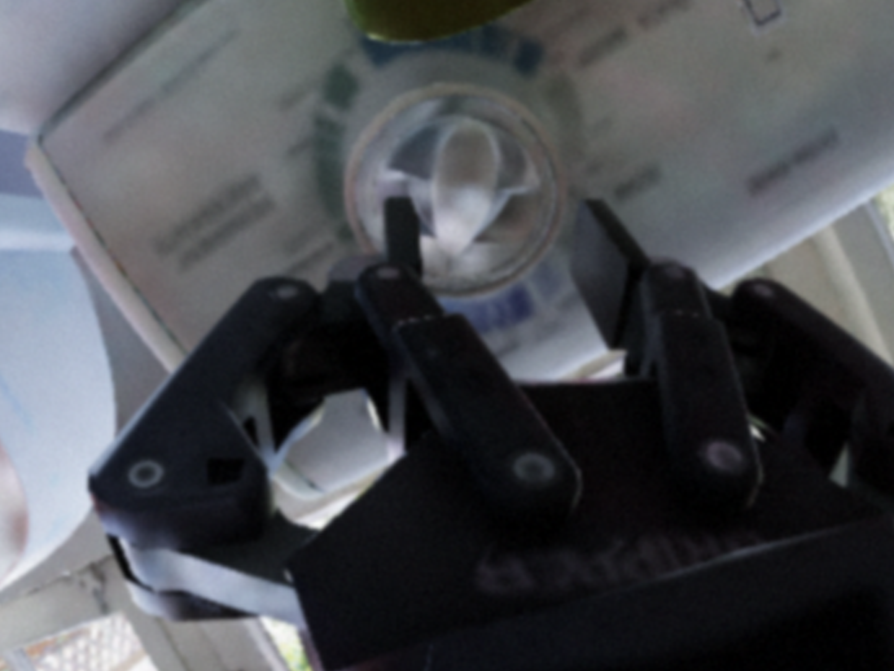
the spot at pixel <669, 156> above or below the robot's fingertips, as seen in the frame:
above
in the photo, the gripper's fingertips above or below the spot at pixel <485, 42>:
below
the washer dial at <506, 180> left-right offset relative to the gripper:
right by 0.8 centimetres
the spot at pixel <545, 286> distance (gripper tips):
6.0 centimetres
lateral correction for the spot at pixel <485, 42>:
right by 0.4 centimetres
